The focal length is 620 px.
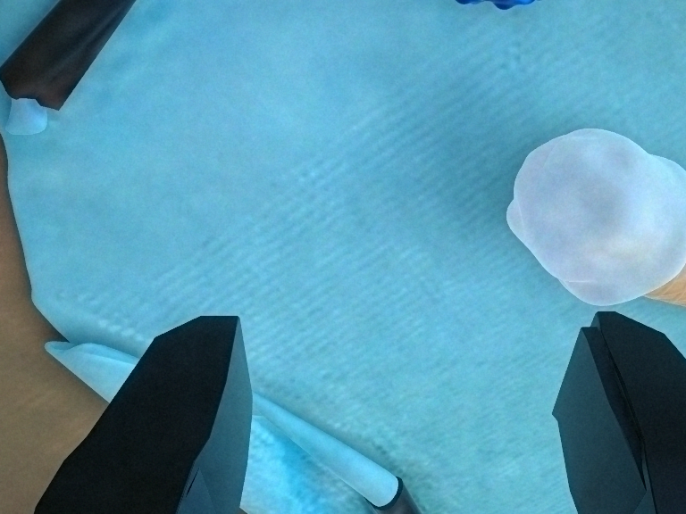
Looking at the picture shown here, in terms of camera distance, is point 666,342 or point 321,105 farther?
point 321,105

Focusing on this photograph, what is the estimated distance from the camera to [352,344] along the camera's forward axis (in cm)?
19.8

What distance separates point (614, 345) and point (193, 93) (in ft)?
0.406

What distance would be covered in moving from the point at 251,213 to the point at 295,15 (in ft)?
0.180

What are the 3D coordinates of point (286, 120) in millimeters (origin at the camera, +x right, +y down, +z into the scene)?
(-15, -37, 170)

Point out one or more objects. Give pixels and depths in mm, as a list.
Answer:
- ice cream cone [643,226]: 140 mm

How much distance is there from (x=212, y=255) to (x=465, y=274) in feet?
0.250

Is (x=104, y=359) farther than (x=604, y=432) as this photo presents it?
Yes

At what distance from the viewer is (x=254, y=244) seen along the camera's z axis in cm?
18.3

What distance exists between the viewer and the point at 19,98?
0.157 metres

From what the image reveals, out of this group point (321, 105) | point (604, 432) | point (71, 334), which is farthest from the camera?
point (71, 334)

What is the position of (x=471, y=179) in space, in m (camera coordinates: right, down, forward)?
(0.037, -0.022, 0.178)

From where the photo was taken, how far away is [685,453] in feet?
0.237

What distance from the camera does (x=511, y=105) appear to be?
171mm

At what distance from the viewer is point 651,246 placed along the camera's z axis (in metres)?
0.143

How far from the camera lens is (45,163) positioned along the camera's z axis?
0.171m

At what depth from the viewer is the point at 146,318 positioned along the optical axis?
191 millimetres

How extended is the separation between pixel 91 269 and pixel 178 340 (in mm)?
101
